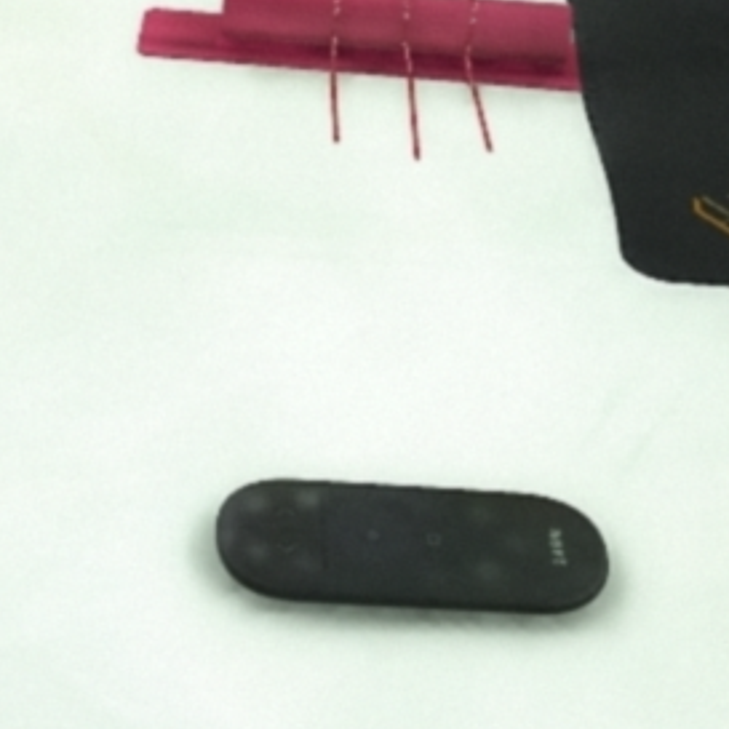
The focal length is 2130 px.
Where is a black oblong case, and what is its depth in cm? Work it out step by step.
Position in the image: (332, 559)
Edge pixels: (216, 535), (608, 559)
Span in the image = sqrt((608 - 216)^2 + (559 - 535)^2) = 393 px
Physical span ≈ 11.9 cm
Distance = focal length * physical span / span in the image = 2130 * 11.9 / 393 = 64.5 cm
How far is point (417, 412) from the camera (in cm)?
71.9
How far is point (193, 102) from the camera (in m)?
0.895
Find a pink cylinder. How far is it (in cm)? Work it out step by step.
Position in the image: (367, 41)
Edge pixels: (136, 43), (579, 75)
Span in the image = sqrt((579 - 136)^2 + (75 - 43)^2) = 444 px
Physical span ≈ 19.3 cm
Distance = focal length * physical span / span in the image = 2130 * 19.3 / 444 = 92.6 cm
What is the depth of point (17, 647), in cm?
61.7
